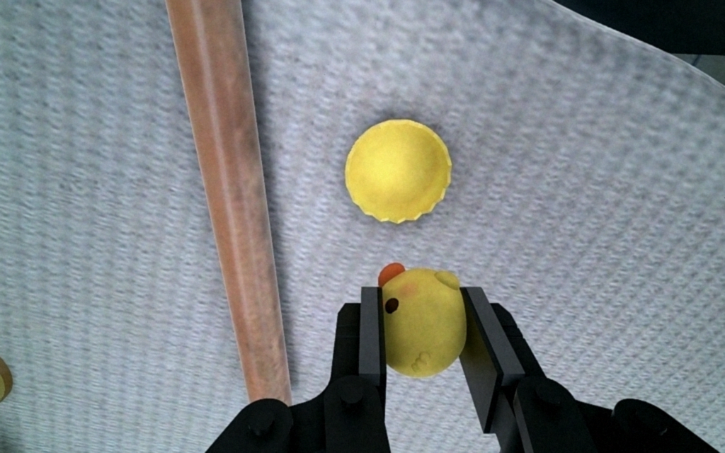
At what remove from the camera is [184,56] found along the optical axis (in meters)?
0.134

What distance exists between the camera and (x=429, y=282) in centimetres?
11.2

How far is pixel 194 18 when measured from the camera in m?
0.127

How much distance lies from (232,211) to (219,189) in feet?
0.037

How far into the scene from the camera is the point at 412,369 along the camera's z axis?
106 mm

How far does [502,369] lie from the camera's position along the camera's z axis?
0.087m

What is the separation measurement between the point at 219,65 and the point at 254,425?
0.397 ft

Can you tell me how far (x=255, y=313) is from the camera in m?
0.187

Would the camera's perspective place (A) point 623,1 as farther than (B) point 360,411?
Yes

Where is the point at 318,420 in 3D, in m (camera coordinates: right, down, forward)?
(-0.010, 0.042, 0.080)

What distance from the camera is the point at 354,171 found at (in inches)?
6.74

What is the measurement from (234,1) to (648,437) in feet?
0.559

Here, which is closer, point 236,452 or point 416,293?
point 236,452

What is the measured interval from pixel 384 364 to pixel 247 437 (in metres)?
0.033

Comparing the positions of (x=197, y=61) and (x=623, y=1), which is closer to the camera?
(x=197, y=61)

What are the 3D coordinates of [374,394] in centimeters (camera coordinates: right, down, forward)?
(0.3, 3.7, 8.0)

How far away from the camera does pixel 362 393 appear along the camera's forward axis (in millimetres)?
78
